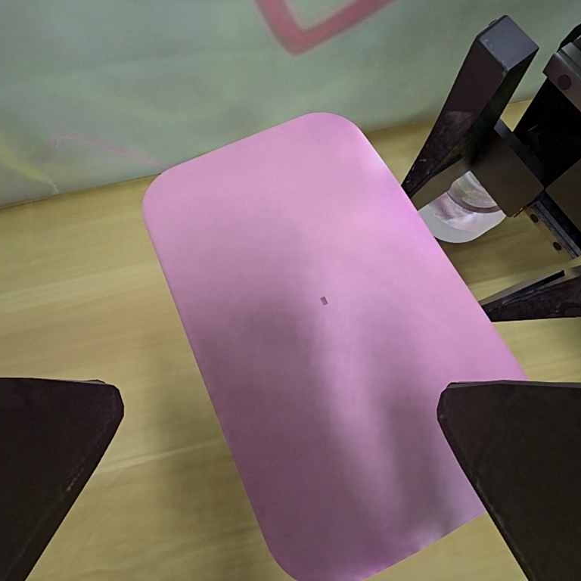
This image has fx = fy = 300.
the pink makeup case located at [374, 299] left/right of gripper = Right
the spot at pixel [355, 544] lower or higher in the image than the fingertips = Lower
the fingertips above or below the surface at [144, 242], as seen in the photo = Below
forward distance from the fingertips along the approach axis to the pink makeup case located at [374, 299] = 2.1 inches
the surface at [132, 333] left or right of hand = Left
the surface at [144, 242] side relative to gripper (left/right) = Left
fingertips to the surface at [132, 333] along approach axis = 6.5 inches
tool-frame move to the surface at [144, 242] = Left 5.3 inches / down 1.1 inches / forward 8.7 inches
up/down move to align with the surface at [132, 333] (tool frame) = Down 3.7 inches
